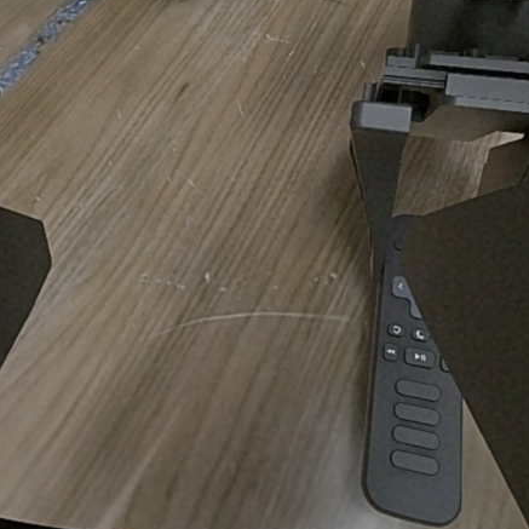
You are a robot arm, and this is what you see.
Operator: What lateral offset do the fingertips have to make up to be aligned with the spot at column 354, row 527?
Robot: 5.8 centimetres right
Operator: Please say whether the spot at column 80, row 247 lies to the right of the robot's hand.
Robot: no
Operator: How much up or down, in gripper terms, separates the jaws' aim from the spot at column 80, row 247?
Robot: 13.6 centimetres down
Operator: How far ahead along the tool axis is the spot at column 354, row 527 from the TCP?
Robot: 3.6 centimetres
Operator: How much up or down, in gripper terms, separates the jaws' aim from the spot at column 354, row 527?
Robot: 19.2 centimetres down
